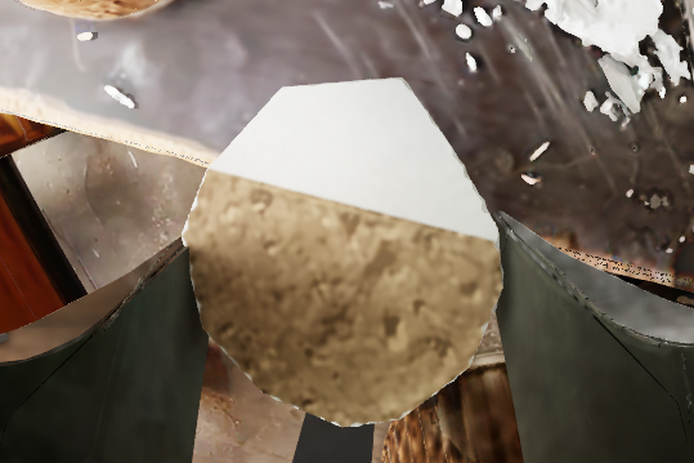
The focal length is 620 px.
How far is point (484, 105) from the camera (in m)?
0.19
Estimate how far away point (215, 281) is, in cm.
12.8
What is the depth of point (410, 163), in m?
0.12
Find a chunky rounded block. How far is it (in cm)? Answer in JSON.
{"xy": [335, 188], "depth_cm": 12.6}
